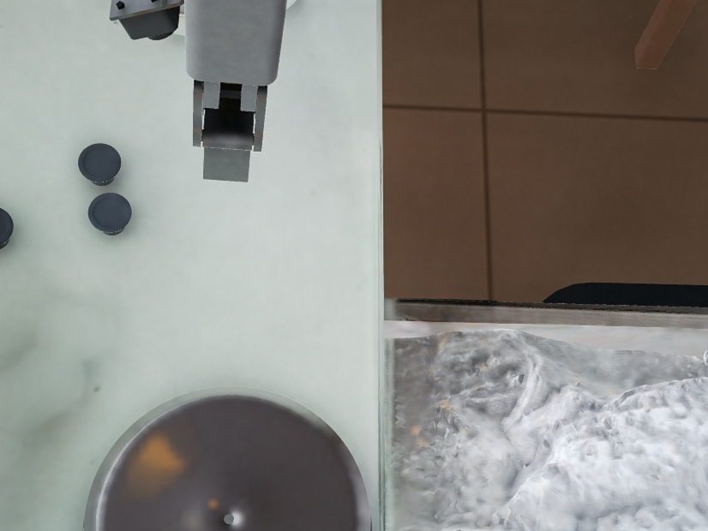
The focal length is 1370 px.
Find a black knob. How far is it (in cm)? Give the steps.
Position in the image: (105, 169)
Opposite edges: (82, 151), (117, 174)
Span in pixels = √((117 - 82)² + (174 - 151)²) = 42 px
True span ≈ 2.5 cm
Depth = focal length × true span / span in pixels = 1370 × 2.5 / 42 = 81.5 cm
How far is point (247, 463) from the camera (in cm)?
72.6
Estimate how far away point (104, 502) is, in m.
0.709
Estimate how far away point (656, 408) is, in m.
0.793
